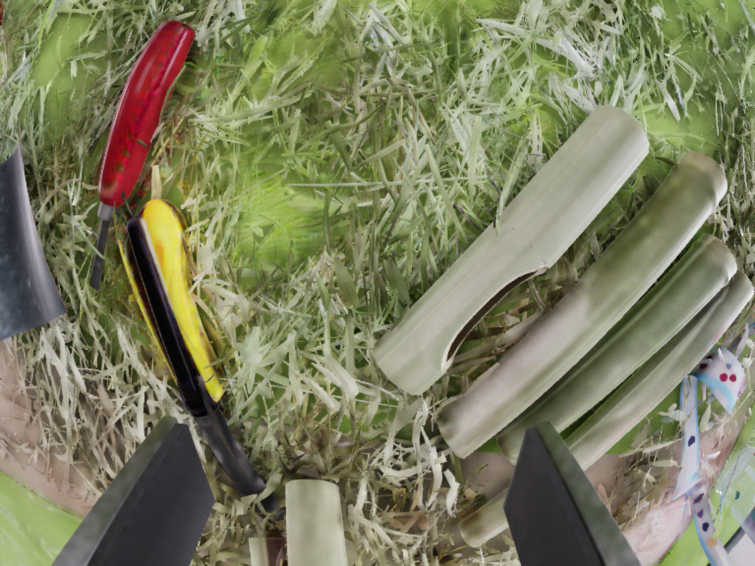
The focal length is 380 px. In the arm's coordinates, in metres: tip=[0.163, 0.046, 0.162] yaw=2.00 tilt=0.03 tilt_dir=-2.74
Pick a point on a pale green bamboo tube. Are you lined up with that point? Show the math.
Pale green bamboo tube: pixel (411, 365)
Spot straight below the gripper: (366, 305)
Offset right in the picture: about 0.020 m
Offset up in the picture: about -0.016 m
Picture right, in the arm's axes = (cos(yaw), sin(yaw)) = (cos(2.00), sin(2.00)) = (-0.416, 0.909)
Picture up, in the arm's axes = (-sin(yaw), cos(yaw)) = (-0.909, -0.416)
Move = offset right * picture right + offset up * picture up = 0.020 * (-0.416, 0.909) + (-0.016) * (-0.909, -0.416) = (0.006, 0.025) m
Target = tip + move = (0.163, 0.046) + (0.006, 0.025) = (0.169, 0.071) m
Length of the move = sqrt(0.006^2 + 0.025^2) = 0.026 m
Lined up (within 0.02 m)? 0.026 >= 0.02, so no
